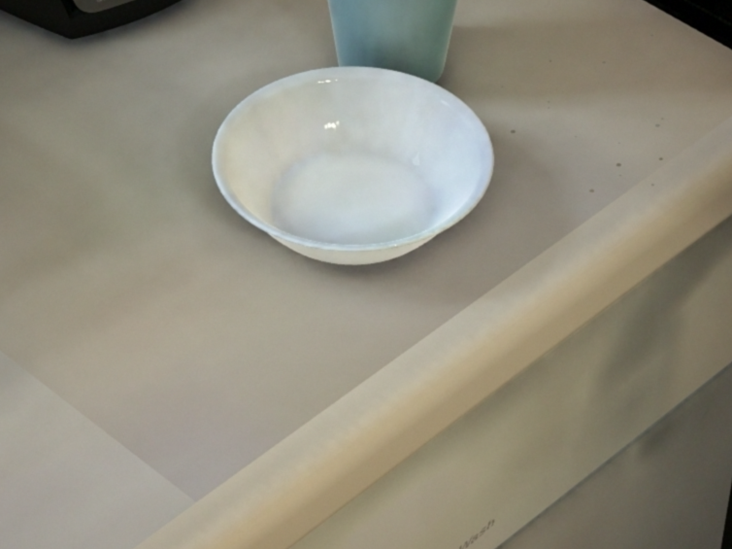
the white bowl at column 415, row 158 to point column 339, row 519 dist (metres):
0.19
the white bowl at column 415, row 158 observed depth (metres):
1.29
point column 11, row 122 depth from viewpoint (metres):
1.32
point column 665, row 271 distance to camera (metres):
1.34
